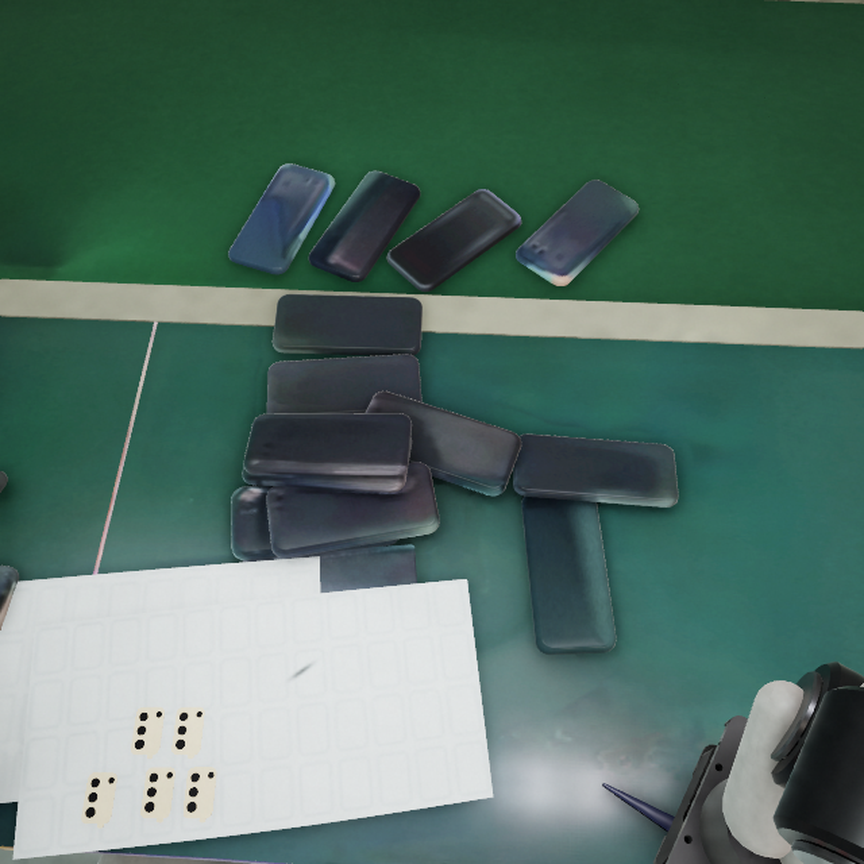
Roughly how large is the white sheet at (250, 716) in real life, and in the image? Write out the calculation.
Real size ≈ 29.4 cm
Endpoints: (24, 743), (480, 689)
Size in pixels = √((480 - 24)² + (743 - 689)²) = 459 px
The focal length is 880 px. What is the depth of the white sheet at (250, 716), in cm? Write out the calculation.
Depth = focal length · real size / size in pixels = 880 · 29.4 / 459 = 56.4 cm
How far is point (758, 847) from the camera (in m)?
0.388
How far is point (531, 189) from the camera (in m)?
0.800
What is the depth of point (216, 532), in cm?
63.6
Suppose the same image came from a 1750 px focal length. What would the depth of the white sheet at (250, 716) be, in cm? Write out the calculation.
Depth = focal length · real size / size in pixels = 1750 · 29.4 / 459 = 112.1 cm
